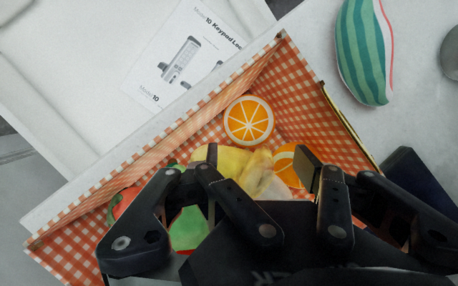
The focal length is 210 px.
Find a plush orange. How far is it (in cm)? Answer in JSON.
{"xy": [252, 127], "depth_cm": 21.4}
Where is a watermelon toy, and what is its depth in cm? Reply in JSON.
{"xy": [354, 20], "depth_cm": 21.5}
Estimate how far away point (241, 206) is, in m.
0.085
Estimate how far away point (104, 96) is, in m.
0.391
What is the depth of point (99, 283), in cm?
19.2
